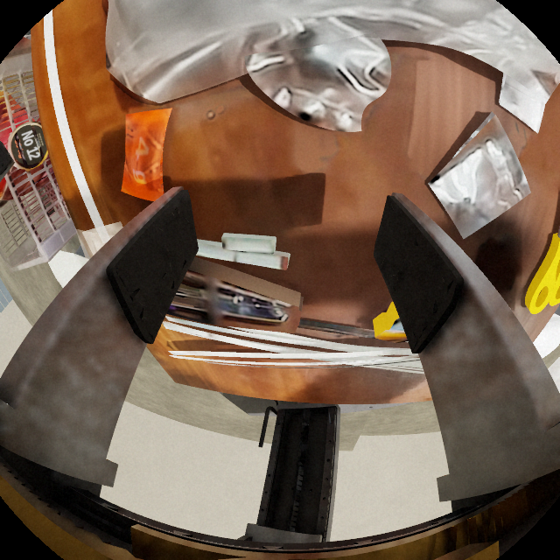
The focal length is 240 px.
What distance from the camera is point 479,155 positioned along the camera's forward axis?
0.07 metres

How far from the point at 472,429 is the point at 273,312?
11.9 centimetres

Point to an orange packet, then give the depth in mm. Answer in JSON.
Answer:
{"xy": [141, 129], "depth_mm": 90}

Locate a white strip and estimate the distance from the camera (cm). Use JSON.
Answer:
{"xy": [91, 210], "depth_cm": 12.6}

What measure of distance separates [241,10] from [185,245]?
78mm

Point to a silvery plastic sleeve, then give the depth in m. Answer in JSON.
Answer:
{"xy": [467, 199], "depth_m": 0.089}

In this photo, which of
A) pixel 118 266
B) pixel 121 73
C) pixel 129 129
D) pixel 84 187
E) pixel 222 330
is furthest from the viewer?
pixel 222 330

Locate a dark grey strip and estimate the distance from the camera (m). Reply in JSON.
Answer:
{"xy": [334, 330], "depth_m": 0.160}

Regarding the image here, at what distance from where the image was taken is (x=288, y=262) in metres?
0.13

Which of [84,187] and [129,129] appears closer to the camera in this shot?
[129,129]

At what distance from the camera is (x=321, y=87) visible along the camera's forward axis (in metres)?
0.07

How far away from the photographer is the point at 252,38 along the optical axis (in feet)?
0.18

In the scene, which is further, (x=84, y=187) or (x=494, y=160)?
(x=84, y=187)

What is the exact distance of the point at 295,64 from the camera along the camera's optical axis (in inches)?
2.56

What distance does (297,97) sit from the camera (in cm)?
7.6

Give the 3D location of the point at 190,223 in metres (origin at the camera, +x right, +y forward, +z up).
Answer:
(-0.030, 0.076, 0.019)

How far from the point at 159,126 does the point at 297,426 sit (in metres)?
0.58

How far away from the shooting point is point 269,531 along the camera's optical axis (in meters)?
0.26

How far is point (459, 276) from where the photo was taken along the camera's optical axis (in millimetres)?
38

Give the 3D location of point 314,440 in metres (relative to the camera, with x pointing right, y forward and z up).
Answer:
(0.075, 0.446, -0.348)

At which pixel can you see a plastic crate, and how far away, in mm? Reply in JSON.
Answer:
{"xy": [45, 249], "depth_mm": 284}

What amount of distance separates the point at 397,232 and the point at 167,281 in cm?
6.6
